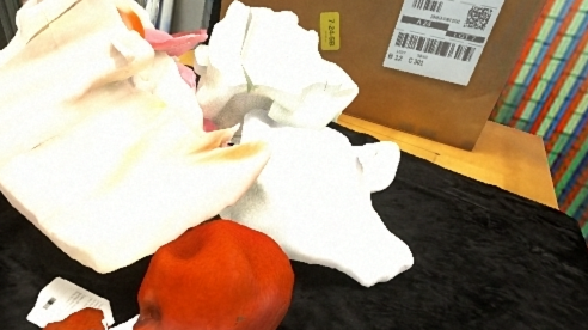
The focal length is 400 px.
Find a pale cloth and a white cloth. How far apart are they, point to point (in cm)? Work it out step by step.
Pale cloth: pixel (35, 117), depth ≈ 27.6 cm
White cloth: pixel (306, 83), depth ≈ 36.3 cm
Difference in the image plane ≈ 20.6 cm
Depth difference = 36.3 − 27.6 = 8.7 cm
Straight-line distance = √(difference in the image plane² + depth difference²) = √(20.6² + 8.7²) = 22.4 cm
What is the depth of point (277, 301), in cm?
19.4
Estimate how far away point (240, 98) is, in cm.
37.1
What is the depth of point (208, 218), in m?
0.223
